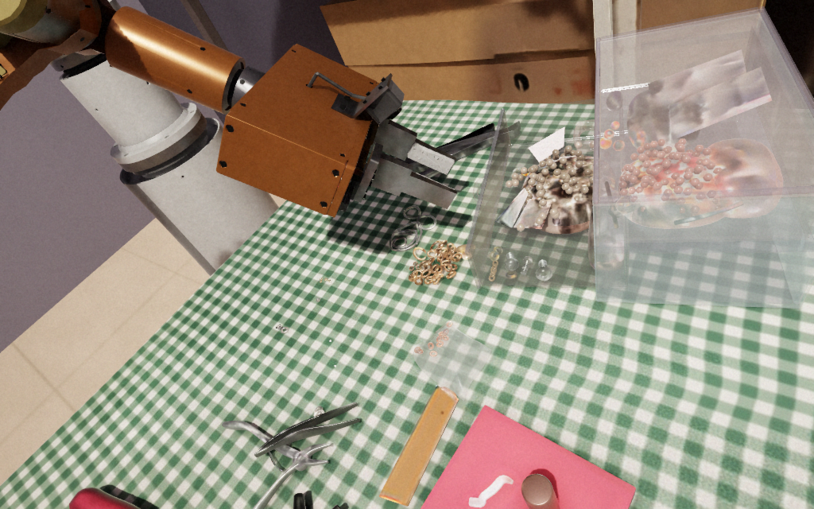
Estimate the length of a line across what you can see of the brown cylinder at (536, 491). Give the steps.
True size: about 1.5 cm
Edges: (521, 491), (554, 491)
Size in the image = 554 - 521 = 33 px
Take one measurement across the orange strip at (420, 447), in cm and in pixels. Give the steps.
True size: about 7.4 cm
Edges: (393, 501), (449, 390)
Size in the image = sqrt((449 - 393)^2 + (501 - 390)^2) = 124 px
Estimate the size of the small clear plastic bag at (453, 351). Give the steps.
True size: about 4.0 cm
Edges: (434, 380), (466, 335)
Size in the image = sqrt((466 - 434)^2 + (380 - 335)^2) = 55 px
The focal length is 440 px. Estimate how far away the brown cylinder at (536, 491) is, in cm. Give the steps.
Depth = focal length * true size / size in the image = 440 * 1.5 / 33 = 20.0 cm
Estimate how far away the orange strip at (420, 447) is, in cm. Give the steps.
Depth = focal length * true size / size in the image = 440 * 7.4 / 124 = 26.3 cm
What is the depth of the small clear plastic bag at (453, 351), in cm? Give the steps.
Depth = focal length * true size / size in the image = 440 * 4.0 / 55 = 32.0 cm
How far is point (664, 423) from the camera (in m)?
0.244
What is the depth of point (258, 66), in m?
1.865
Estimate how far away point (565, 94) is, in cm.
94.1
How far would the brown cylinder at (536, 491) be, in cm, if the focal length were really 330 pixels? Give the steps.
Depth = focal length * true size / size in the image = 330 * 1.5 / 33 = 15.0 cm
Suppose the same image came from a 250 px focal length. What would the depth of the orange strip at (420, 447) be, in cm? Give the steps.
Depth = focal length * true size / size in the image = 250 * 7.4 / 124 = 14.9 cm
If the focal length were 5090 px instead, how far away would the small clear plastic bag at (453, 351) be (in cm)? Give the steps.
Depth = focal length * true size / size in the image = 5090 * 4.0 / 55 = 370.2 cm
